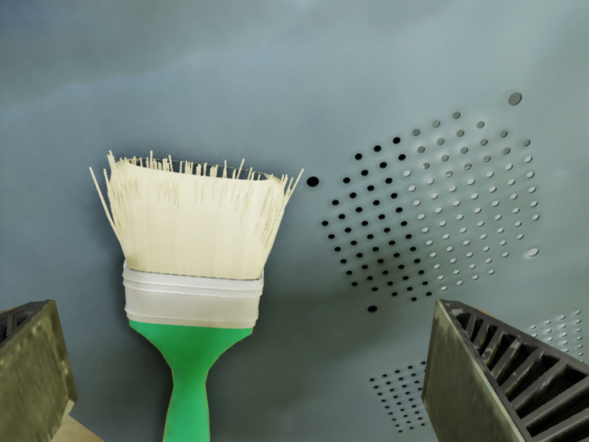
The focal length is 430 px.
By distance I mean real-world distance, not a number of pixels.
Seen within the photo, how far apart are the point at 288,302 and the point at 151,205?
79 millimetres

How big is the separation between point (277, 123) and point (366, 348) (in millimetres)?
124

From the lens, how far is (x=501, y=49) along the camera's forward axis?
134mm

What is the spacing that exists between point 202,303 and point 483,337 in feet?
0.378

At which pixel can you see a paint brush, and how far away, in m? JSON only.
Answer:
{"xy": [193, 318], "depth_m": 0.173}

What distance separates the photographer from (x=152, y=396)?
0.222m

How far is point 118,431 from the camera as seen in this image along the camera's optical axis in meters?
0.238

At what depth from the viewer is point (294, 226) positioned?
16.7 cm

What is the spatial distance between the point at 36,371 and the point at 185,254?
7.3 cm

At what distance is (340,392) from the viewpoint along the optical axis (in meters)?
0.231

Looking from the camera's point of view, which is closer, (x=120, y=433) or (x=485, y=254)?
(x=485, y=254)

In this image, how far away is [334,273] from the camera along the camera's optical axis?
182 millimetres

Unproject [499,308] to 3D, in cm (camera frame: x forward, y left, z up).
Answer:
(20.1, -9.5, -4.0)

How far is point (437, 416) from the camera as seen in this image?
8.8 centimetres

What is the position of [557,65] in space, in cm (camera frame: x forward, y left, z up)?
(13.8, -8.4, 4.9)

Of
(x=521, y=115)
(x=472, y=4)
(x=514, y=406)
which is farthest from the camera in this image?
(x=521, y=115)

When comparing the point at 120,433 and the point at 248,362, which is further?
the point at 120,433

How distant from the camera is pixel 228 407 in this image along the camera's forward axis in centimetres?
23.2
